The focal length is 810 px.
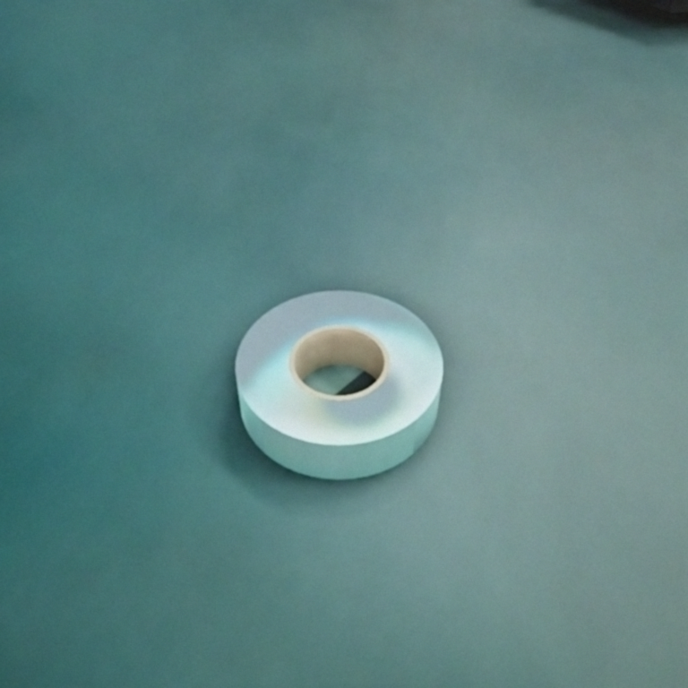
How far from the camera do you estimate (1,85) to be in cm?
32.8

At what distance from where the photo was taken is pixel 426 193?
278mm

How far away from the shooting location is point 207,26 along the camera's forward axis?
0.36 meters

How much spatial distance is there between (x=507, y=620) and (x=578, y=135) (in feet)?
0.64

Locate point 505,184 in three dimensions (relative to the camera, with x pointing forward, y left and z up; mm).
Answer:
(282, -56, 55)

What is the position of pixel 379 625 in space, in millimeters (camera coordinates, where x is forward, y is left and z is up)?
(173, -8, -60)

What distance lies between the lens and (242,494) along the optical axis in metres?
0.20

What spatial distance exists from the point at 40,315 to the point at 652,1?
0.944 feet

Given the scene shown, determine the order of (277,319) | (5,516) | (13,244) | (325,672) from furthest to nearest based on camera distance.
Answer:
(13,244) > (277,319) > (5,516) > (325,672)

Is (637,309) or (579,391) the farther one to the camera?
(637,309)

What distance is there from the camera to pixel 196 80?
331 mm

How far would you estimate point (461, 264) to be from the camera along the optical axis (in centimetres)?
25.3

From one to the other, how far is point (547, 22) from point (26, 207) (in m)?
0.24

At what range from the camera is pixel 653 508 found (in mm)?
193

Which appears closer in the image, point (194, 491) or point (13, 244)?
point (194, 491)

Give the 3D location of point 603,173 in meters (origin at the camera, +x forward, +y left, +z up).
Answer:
(0.287, -0.091, 0.060)

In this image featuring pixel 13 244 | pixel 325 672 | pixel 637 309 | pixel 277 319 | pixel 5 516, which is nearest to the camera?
pixel 325 672

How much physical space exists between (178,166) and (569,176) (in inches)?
5.43

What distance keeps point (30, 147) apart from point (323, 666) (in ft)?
0.72

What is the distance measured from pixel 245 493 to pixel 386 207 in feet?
0.39

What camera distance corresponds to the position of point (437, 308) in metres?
0.24

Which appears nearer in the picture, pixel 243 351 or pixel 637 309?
pixel 243 351

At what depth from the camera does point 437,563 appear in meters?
0.18
